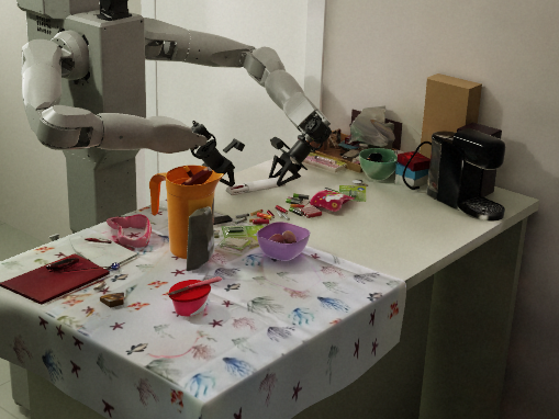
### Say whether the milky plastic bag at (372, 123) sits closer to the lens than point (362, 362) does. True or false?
False.

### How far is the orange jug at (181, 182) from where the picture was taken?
~2.74 metres.

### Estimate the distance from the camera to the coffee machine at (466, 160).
~3.01 metres.

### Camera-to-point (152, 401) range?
~2.23 metres.

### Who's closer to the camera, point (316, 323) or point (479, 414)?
Point (316, 323).

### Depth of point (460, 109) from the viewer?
~3.17 metres.

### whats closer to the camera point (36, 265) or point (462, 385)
Point (36, 265).

